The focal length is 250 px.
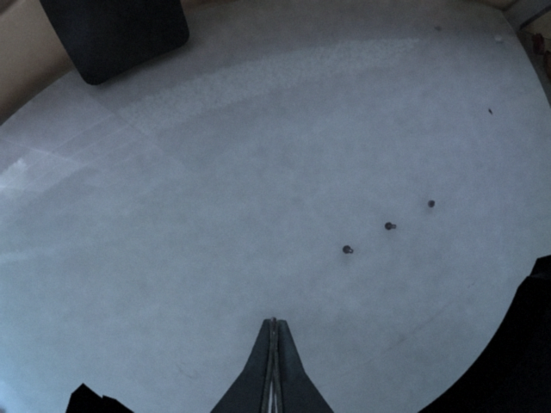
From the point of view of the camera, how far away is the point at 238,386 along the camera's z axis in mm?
62

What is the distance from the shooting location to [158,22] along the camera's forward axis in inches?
4.09

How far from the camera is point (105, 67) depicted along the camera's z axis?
0.110 m

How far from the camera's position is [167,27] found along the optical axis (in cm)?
10.8

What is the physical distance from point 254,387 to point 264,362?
12mm

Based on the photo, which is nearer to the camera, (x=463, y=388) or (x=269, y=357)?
(x=463, y=388)

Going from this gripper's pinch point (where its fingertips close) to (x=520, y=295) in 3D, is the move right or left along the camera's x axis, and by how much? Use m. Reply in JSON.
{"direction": "right", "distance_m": 0.016}

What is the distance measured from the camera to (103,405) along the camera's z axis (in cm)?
0.9

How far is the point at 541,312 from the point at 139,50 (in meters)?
0.171

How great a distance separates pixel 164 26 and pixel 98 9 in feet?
0.132

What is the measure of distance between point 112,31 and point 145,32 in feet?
0.065

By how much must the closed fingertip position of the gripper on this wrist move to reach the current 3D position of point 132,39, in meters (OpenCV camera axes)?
(-0.079, -0.149, 0.001)

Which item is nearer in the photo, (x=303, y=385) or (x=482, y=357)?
(x=482, y=357)

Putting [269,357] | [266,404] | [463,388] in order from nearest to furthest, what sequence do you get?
[463,388], [266,404], [269,357]

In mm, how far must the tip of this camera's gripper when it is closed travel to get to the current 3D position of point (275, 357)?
27

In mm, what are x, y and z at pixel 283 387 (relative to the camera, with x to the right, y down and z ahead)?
(2, 54, 62)

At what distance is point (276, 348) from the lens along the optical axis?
3.25 inches

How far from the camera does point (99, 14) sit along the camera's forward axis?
83mm

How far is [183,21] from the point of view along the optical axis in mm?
110

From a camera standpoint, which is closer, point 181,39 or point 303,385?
point 303,385

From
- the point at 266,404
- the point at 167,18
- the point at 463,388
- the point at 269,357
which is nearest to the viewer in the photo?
the point at 463,388

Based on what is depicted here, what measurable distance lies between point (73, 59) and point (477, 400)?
0.182 m

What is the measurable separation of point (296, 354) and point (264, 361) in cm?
1.2

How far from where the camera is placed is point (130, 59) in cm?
11.4

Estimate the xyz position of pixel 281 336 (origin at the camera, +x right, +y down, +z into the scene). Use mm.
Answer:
(2, 51, 90)

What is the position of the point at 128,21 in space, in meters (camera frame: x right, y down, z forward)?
(-0.079, -0.100, 0.095)
